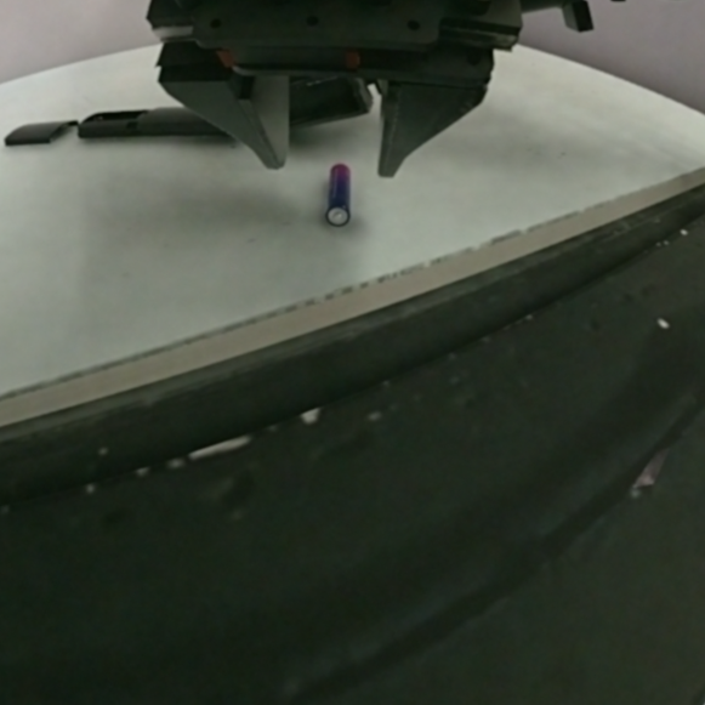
Would you say the black remote control at (111, 129) sits under 11 centimeters away from the camera? Yes or no?
no
What's the depth to the point at (267, 700) in centimetres? Just the number.
7.1
How far is the black remote control at (111, 129) located from the point at (626, 600) in centimetres? Just the number.
34.4
Which one is closer to the lens, the point at (549, 465) or the point at (626, 600), in this image?
point at (626, 600)
the depth at the point at (672, 448) in centimetres? Just the number.
11.1
I want the one farther from the camera, the point at (234, 675) or the point at (342, 424).
point at (342, 424)
Could you check if the point at (226, 413) is closer to the camera than 7.3 centimeters? Yes or no?
no
